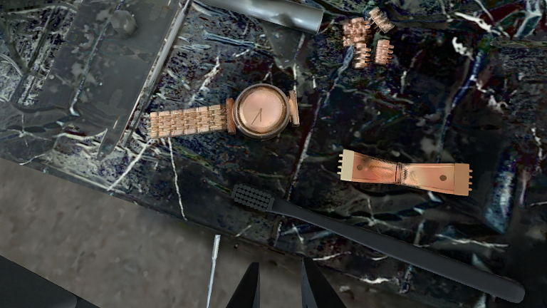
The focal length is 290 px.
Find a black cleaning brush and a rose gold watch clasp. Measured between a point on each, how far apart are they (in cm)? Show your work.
Black cleaning brush: at (420, 259), depth ≈ 18.4 cm
Rose gold watch clasp: at (369, 165), depth ≈ 19.9 cm
Offset in the image plane ≈ 6.5 cm
Depth offset = 19.9 - 18.4 = 1.5 cm
Total distance = sqrt(offset in the image plane^2 + depth offset^2) = sqrt(6.5^2 + 1.5^2) = 6.7 cm
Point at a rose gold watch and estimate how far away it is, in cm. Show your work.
Position in the image: (253, 108)
Opposite edges: (150, 112), (298, 112)
Size in the image = 298 - 150 = 148 px
True size ≈ 11.1 cm
Depth = focal length * true size / size in the image = 290 * 11.1 / 148 = 21.8 cm
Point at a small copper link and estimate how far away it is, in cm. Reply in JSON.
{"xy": [378, 60], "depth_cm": 21.2}
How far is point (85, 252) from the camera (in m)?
0.211
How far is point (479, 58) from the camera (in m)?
0.208
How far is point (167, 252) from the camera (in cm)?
20.6
